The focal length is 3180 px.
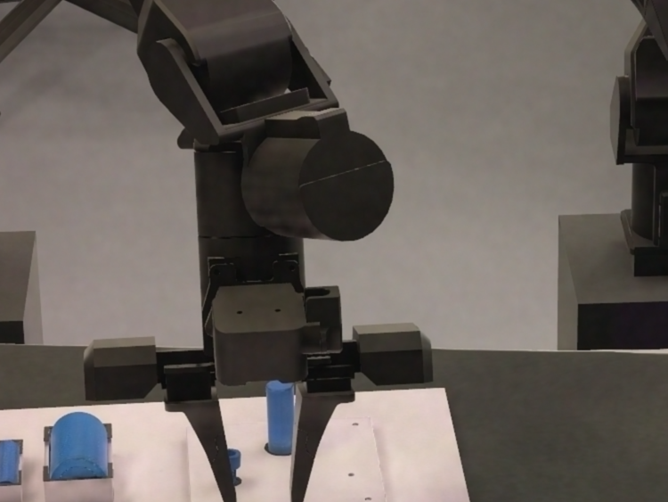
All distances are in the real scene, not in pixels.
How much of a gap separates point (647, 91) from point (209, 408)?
18.16 inches

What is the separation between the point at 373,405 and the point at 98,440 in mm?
184

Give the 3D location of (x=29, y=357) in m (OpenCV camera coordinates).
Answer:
(-0.192, 0.067, 2.004)

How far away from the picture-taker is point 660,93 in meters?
2.030

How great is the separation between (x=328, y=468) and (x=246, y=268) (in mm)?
189

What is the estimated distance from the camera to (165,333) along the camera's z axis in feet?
12.184

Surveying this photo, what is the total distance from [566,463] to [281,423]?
0.170 meters

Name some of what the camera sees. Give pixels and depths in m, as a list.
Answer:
- large blue cylinder (70, 432): 1.836 m
- thin blue rod (9, 450): 1.855 m

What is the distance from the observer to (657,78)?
2.031m

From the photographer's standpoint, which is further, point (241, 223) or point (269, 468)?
point (269, 468)

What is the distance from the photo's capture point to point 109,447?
1.850 m

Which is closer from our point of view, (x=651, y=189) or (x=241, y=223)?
(x=241, y=223)

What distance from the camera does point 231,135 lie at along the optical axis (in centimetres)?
166.1

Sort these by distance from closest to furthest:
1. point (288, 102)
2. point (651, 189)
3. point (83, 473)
1. point (288, 102)
2. point (83, 473)
3. point (651, 189)

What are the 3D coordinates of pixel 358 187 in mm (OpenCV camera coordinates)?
(13, -33, 1638)

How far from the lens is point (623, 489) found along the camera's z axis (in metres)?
1.841

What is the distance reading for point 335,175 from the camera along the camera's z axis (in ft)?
5.355

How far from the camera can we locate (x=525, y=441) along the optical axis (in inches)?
74.63
